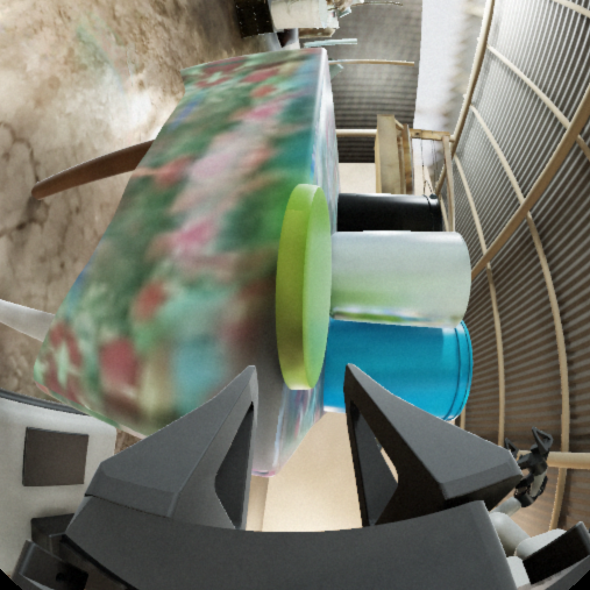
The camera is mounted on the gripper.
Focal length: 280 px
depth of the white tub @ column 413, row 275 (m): 0.30
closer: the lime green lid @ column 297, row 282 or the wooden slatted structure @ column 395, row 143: lime green lid
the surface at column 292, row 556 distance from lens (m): 0.03
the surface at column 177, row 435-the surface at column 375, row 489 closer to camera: surface at column 177, row 435
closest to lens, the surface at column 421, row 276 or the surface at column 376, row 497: surface at column 376, row 497
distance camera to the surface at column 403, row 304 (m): 0.32
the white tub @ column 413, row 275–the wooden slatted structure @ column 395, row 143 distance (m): 0.54
